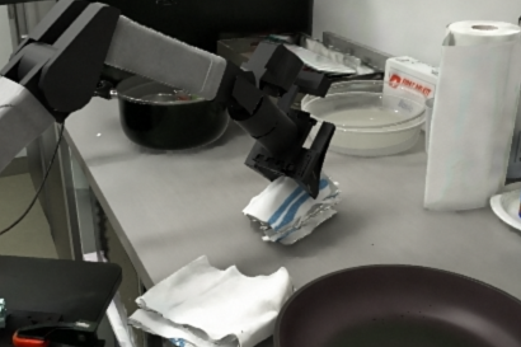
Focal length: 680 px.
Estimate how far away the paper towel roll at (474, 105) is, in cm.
113.3
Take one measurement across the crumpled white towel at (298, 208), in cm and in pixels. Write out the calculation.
Real span ≈ 10.4 cm
Endpoints: (276, 179), (314, 228)
Span in pixels = √((314 − 276)² + (228 − 179)²) = 62 px
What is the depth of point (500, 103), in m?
1.063
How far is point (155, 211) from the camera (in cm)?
116.7
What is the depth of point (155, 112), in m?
1.359
